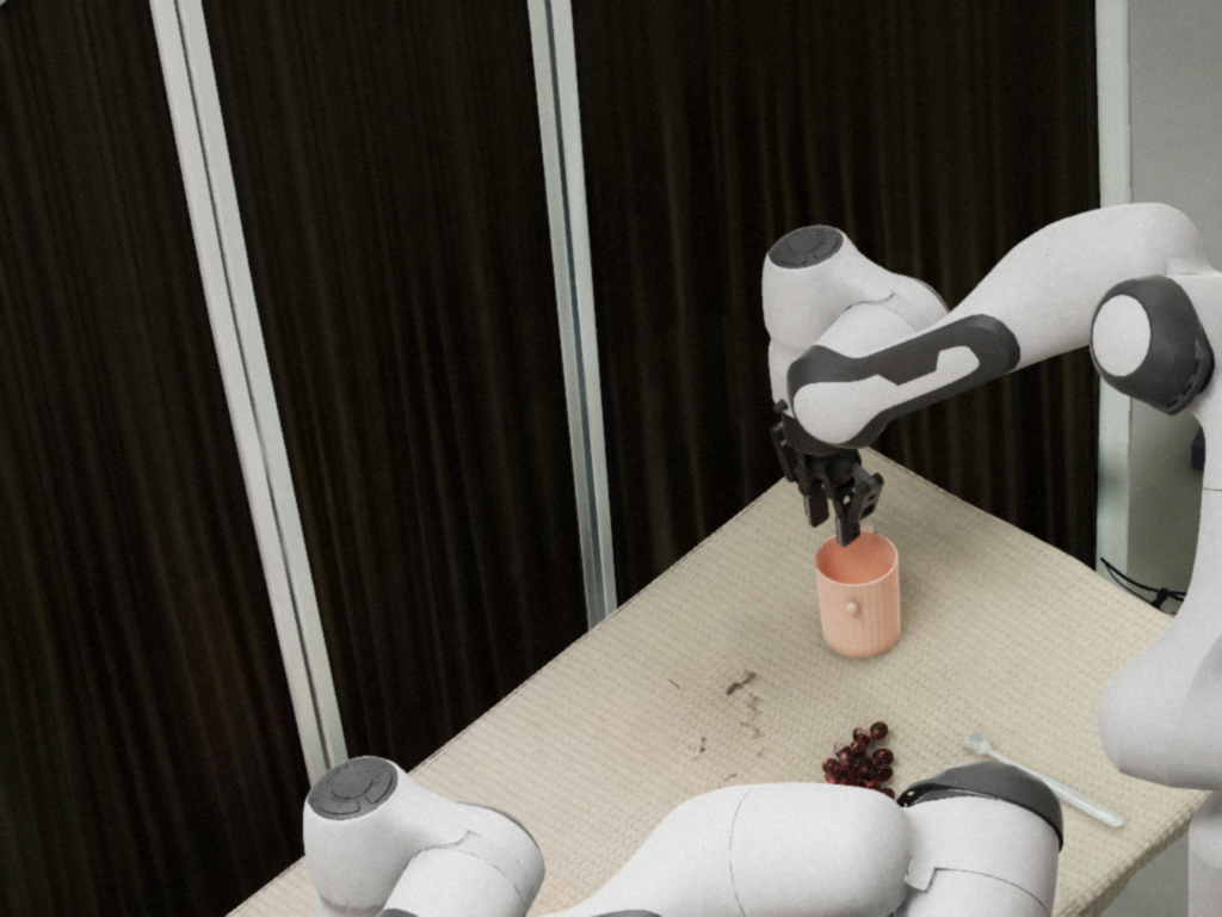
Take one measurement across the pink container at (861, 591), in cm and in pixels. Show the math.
Physical size ≈ 7.6 cm
Edge pixels: (818, 596), (898, 587)
Size in pixels = √((898 − 818)² + (596 − 587)²) = 81 px
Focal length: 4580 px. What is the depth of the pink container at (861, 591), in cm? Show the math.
Depth = focal length × physical size / size in pixels = 4580 × 7.6 / 81 = 429.7 cm
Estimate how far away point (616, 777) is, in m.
4.300
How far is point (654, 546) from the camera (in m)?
4.837
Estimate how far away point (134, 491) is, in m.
4.006
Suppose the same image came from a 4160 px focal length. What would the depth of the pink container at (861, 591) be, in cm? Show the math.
Depth = focal length × physical size / size in pixels = 4160 × 7.6 / 81 = 390.3 cm
